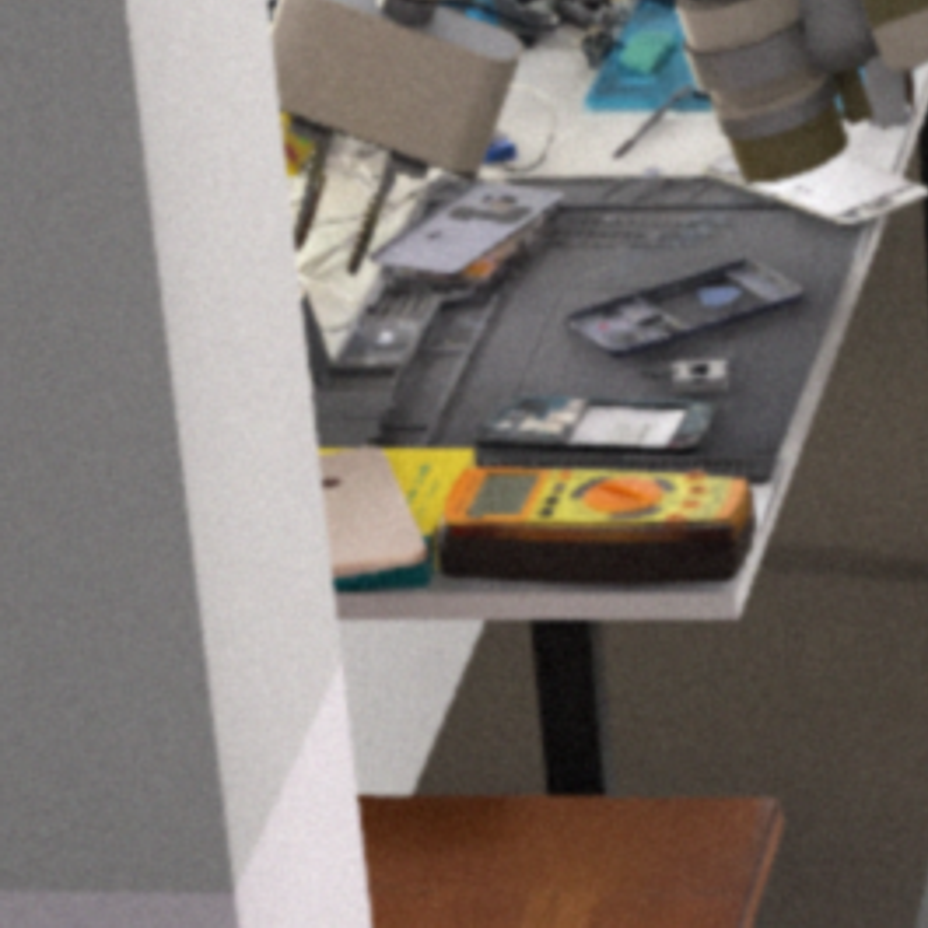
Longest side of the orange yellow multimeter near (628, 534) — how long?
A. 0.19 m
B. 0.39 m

A. 0.19 m

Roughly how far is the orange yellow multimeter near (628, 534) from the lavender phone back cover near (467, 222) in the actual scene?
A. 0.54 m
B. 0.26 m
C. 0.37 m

A. 0.54 m

